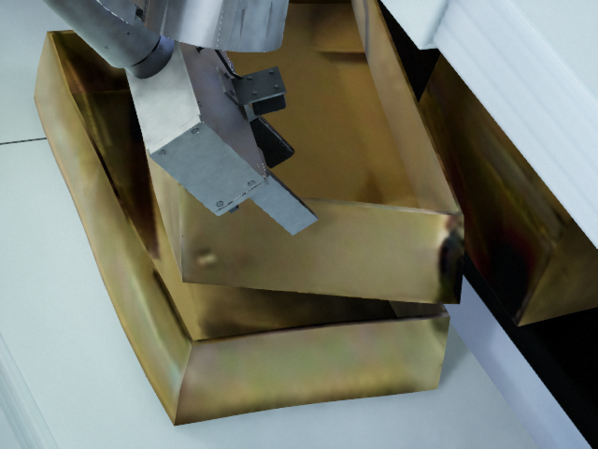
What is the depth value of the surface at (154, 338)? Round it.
roughly 1.3 metres
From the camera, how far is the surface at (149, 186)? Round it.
roughly 1.5 metres
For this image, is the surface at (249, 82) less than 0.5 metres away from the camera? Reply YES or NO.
NO
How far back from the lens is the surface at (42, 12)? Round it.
roughly 1.6 metres
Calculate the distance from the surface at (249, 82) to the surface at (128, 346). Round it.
roughly 0.3 metres
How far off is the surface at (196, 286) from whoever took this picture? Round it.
roughly 1.4 metres
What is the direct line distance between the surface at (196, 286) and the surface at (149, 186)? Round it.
roughly 0.1 metres
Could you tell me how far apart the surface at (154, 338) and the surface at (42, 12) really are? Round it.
roughly 0.5 metres
